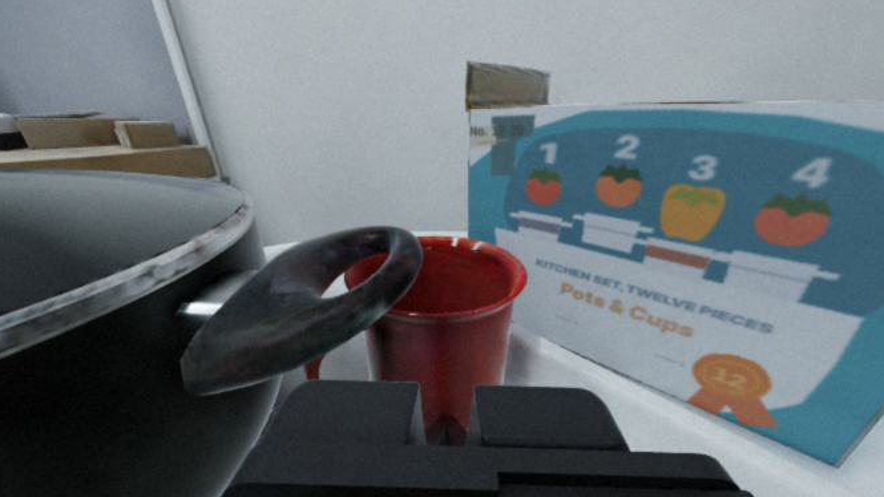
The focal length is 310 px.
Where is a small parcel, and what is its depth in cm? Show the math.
Position in the image: (137, 134)
Edge pixels: (116, 134), (176, 134)
Apparent size = 176 - 116 = 60 px
Physical size ≈ 14.8 cm
Depth = focal length × physical size / apparent size = 310 × 14.8 / 60 = 76.5 cm
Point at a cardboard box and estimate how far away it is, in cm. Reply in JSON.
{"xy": [80, 136], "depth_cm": 74.7}
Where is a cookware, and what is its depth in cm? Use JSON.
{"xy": [103, 243], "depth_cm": 8.9}
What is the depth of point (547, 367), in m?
0.187
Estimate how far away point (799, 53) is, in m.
0.414
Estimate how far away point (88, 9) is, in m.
0.780
